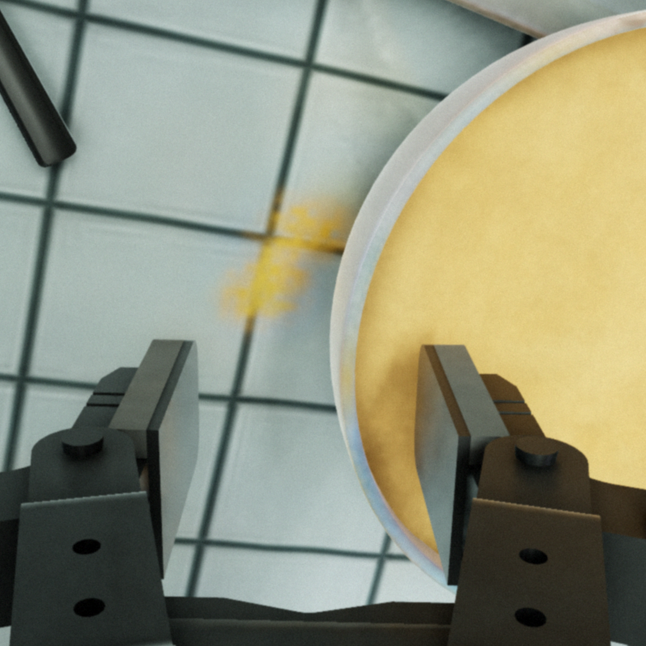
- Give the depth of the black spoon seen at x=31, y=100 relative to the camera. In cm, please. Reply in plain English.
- In this image, the depth of the black spoon seen at x=31, y=100 is roughly 18 cm.
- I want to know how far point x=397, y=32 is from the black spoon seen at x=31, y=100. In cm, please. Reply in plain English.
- From point x=397, y=32 to the black spoon seen at x=31, y=100 it is 8 cm.
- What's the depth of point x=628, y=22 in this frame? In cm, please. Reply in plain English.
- Point x=628, y=22 sits 15 cm from the camera.
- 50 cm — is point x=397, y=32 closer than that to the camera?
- Yes
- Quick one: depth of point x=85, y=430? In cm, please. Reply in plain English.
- From where the picture was taken, point x=85, y=430 is about 11 cm away.
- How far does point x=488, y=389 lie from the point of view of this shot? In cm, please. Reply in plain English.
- The depth of point x=488, y=389 is 15 cm.
